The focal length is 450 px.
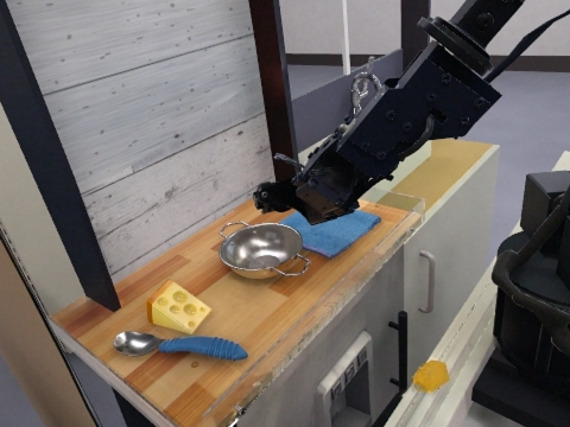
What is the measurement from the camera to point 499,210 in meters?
1.504

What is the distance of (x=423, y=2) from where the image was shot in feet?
2.899

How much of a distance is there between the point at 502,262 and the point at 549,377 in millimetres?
94

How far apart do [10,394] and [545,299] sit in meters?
1.209

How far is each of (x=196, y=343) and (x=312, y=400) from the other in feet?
0.587

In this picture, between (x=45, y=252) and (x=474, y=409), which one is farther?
(x=45, y=252)

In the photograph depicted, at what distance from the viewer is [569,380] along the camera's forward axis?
0.320 metres

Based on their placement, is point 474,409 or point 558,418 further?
point 474,409

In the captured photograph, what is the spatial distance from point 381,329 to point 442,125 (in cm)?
41.4

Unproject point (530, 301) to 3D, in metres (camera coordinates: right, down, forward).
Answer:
(0.151, 0.054, 0.276)

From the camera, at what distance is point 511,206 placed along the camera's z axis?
1513mm

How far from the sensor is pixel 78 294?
1090 millimetres

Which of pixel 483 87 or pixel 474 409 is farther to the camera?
pixel 474 409

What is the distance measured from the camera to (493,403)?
0.339 metres

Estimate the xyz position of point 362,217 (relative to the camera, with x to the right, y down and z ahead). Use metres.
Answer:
(0.100, 0.005, 0.574)

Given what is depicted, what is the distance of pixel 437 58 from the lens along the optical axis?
244mm

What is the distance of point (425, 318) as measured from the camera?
807 mm

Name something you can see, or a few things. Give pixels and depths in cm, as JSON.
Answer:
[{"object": "spoon", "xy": [151, 342], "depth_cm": 43.3}, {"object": "silver metal pan", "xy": [278, 241], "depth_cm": 54.5}, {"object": "yellow cheese wedge", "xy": [175, 312], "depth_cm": 44.6}]
